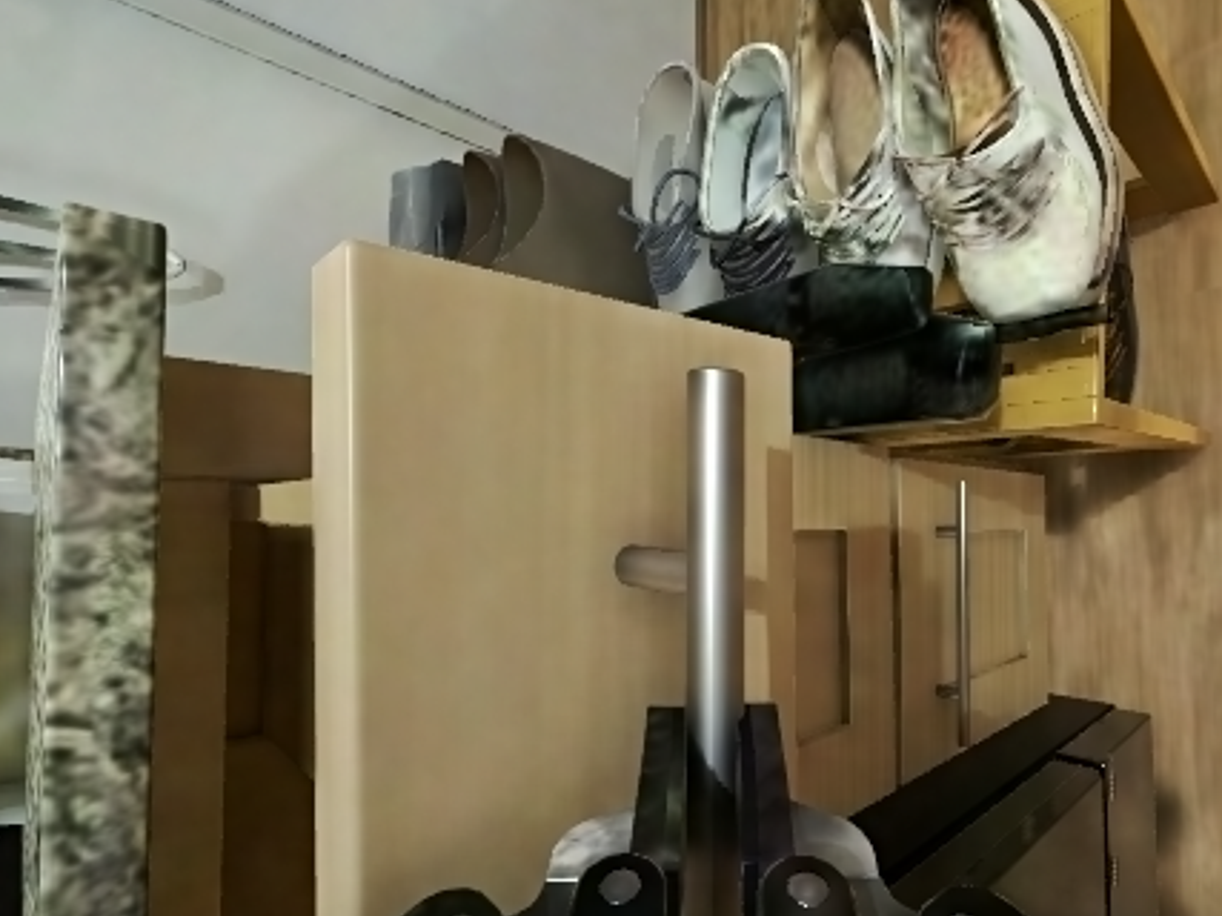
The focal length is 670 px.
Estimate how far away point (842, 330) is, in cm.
38.6
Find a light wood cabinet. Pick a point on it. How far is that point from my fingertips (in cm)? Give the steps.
Where the fingertips would meet: at (714, 748), depth ≈ 13.1 cm
Light wood cabinet: at (951, 510), depth ≈ 55.2 cm
Forward = object depth - fingertip depth = 55.2 - 13.1 = 42.1 cm
Right of the fingertips ≈ 19.5 cm
Down from the fingertips ≈ -3.1 cm
Total distance = √(forward² + right² + down²) = √(42.1² + 19.5² + (-3.1)²) = 46.5 cm
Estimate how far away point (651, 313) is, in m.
0.147
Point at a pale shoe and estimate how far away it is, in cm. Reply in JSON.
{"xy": [983, 144], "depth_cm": 35.7}
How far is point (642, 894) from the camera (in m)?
0.084
